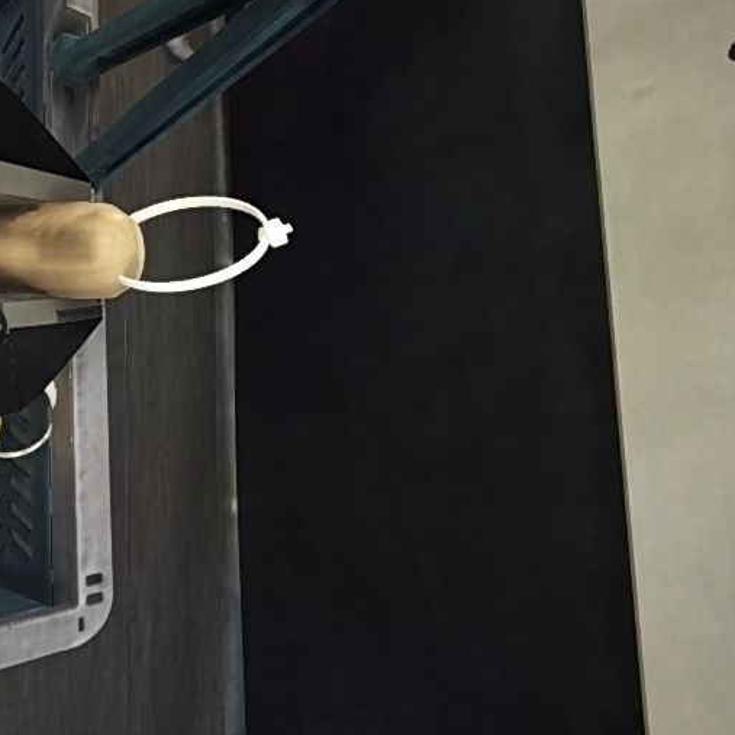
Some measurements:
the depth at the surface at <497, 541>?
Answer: 11.1 inches.
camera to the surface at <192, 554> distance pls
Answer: 14.8 inches.
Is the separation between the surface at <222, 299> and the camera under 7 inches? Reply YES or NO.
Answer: NO.
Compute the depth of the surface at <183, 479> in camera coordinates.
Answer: 14.8 inches.
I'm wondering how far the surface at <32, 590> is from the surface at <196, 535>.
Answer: 7.4 inches.
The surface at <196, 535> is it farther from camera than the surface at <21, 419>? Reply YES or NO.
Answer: YES.
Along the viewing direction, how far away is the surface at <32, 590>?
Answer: 7.6 inches.
